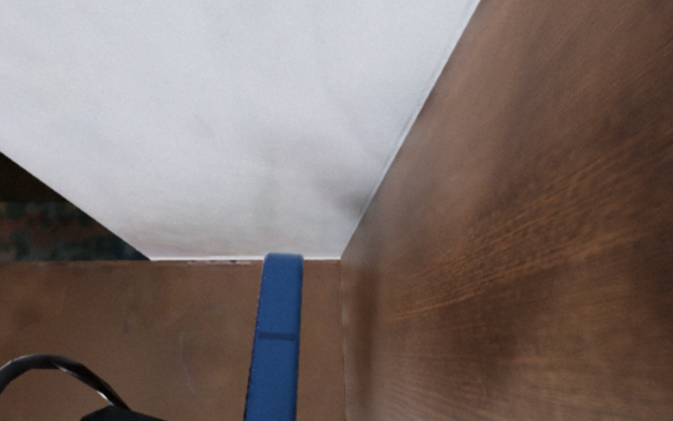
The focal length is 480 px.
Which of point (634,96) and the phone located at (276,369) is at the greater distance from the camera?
point (634,96)

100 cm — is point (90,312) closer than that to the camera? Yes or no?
Yes.

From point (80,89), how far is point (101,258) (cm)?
91

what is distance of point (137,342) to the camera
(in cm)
82

